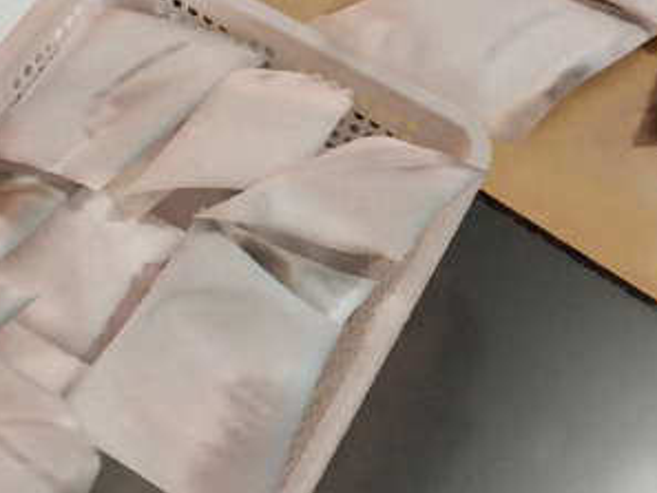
The real-world distance between pixel [306, 281] and the white envelope seen at [100, 85] is approximately 0.188m.
Weighing the white envelope seen at [100, 85] against pixel [527, 40] for camera distance, the nearer is the white envelope seen at [100, 85].
The distance between the camera and pixel [306, 281] comes out to 0.855m.
